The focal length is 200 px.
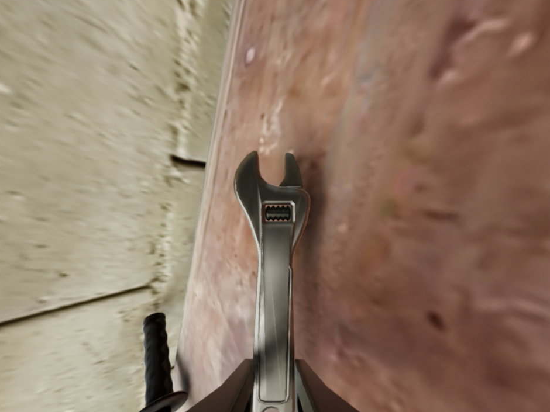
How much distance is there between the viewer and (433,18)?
84mm

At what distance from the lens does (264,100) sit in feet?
0.516

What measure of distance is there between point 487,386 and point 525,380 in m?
0.012

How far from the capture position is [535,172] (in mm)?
65

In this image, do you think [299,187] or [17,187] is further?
[17,187]

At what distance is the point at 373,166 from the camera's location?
0.100 meters

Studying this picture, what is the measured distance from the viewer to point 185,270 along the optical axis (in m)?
0.351

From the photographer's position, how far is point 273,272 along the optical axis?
0.105 metres

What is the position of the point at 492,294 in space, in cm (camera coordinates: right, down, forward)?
(8.0, 3.2, 7.1)

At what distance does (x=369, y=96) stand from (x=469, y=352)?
0.394 feet

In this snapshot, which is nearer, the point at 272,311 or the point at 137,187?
the point at 272,311

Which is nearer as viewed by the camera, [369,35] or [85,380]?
[369,35]

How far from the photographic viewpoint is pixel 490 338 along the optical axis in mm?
71

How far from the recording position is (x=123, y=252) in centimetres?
27.3

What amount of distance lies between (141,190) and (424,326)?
12.19 inches

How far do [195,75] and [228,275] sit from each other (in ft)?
0.846

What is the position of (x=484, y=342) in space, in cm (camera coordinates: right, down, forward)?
(7.8, 5.1, 7.2)
